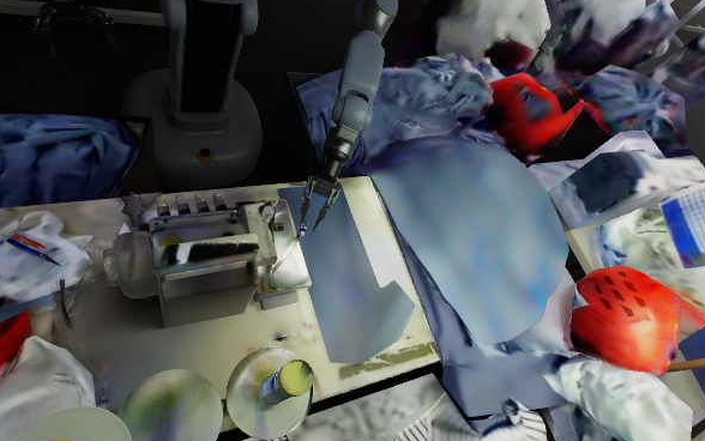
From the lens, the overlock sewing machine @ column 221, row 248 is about 71.2 centimetres away.
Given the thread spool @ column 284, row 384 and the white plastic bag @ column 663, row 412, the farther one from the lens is the white plastic bag.
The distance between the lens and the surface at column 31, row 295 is 84.4 centimetres.
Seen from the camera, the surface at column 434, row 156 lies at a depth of 135.3 centimetres.
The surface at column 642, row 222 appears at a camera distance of 137.4 centimetres.
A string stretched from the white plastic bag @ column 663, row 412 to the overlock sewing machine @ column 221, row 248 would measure 105.5 centimetres.
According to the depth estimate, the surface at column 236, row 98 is 193.9 centimetres from the camera.
